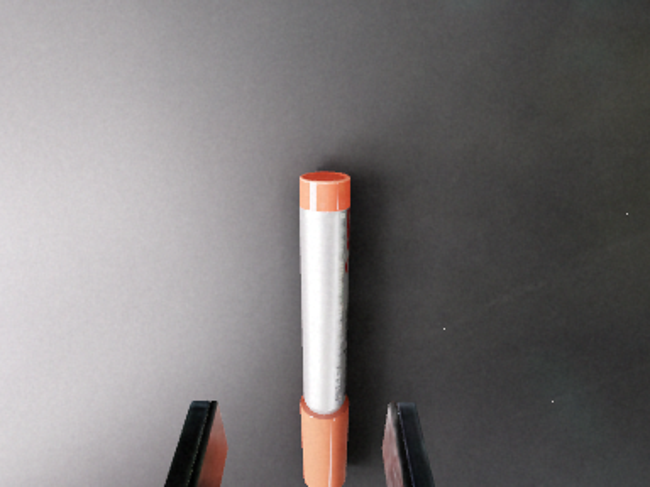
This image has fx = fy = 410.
How far is the marker pen located at (322, 252) from where the fingertips are?
~4.9 cm

Are the gripper fingertips closer than 23 cm to the spot at pixel (596, 119)? Answer yes or no.
Yes

Tell me how far into the scene the spot at pixel (97, 153) sits, measured from the camera.
~13.7 cm

How far must I translate sideways so my jaws align with the spot at pixel (97, 153)?
7.1 cm left

Does the spot at pixel (22, 447) appear on the right-hand side relative to the gripper? Answer yes or no.
No

How much further along its pointing direction must the tool tip go to reach the level of the spot at pixel (22, 447)?
~4.0 cm

